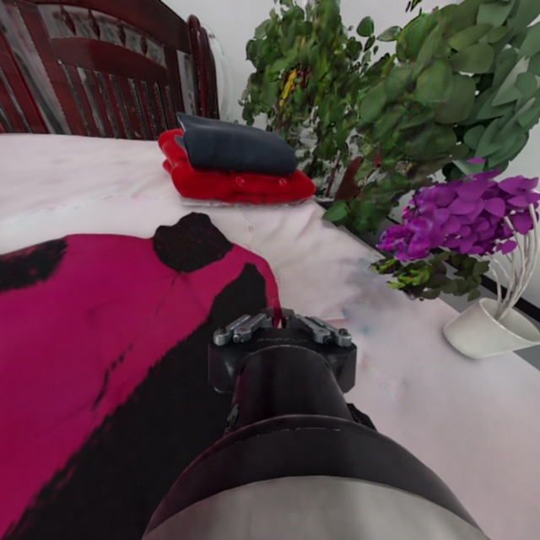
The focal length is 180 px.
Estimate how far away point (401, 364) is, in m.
0.294
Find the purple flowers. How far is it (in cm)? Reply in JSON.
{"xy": [434, 211], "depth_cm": 25.0}
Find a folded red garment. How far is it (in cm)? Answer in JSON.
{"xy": [193, 183], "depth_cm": 40.1}
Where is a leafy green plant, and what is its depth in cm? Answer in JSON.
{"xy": [327, 29], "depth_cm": 50.7}
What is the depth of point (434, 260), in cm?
25.4
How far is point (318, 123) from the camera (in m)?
0.659
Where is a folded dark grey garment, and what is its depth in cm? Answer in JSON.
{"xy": [209, 142], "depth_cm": 38.8}
